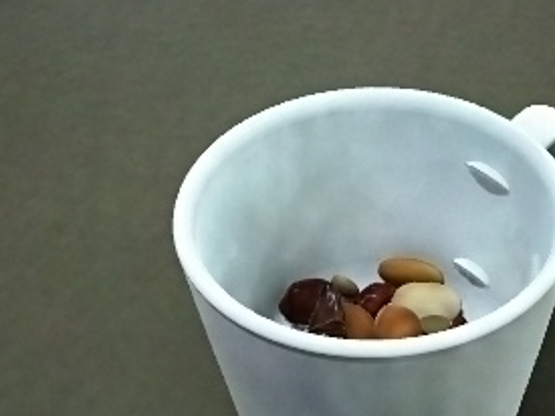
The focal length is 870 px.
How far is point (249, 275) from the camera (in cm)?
23.7
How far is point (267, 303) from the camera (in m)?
0.247
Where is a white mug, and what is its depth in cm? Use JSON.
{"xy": [235, 225], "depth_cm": 22.4}
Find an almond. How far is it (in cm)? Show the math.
Pixel: (402, 271)
Opposite edges: (377, 273), (441, 273)
Size in the image = 441 - 377 = 64 px
True size ≈ 2.0 cm
Depth = focal length * true size / size in the image = 870 * 2.0 / 64 = 27.2 cm
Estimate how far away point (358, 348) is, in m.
0.164
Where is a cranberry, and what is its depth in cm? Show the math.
Pixel: (297, 303)
Opposite edges: (289, 322), (311, 278)
Size in the image = sqrt((311 - 289)^2 + (322 - 278)^2) = 49 px
True size ≈ 1.4 cm
Depth = focal length * true size / size in the image = 870 * 1.4 / 49 = 24.9 cm
